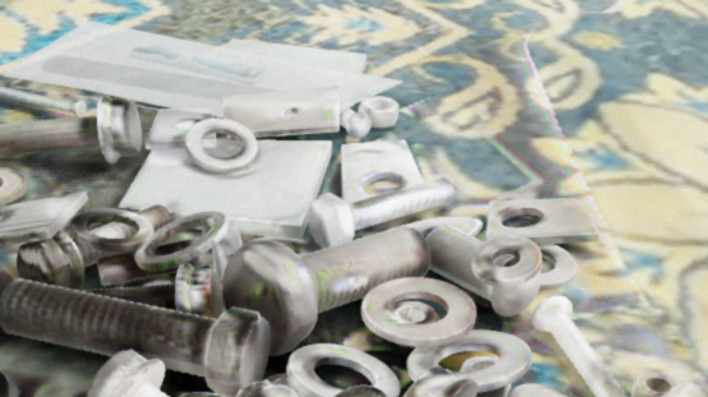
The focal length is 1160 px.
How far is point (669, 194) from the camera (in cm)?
27.6
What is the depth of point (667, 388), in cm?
20.7
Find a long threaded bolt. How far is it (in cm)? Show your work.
Position in the image: (105, 331)
Edges: (2, 294), (268, 361)
Span in the image = √((268 − 2)² + (361 − 294)²) = 274 px
True span ≈ 5.0 cm
Depth = focal length × true span / span in the image = 1160 × 5.0 / 274 = 21.2 cm
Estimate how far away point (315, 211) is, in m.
0.245
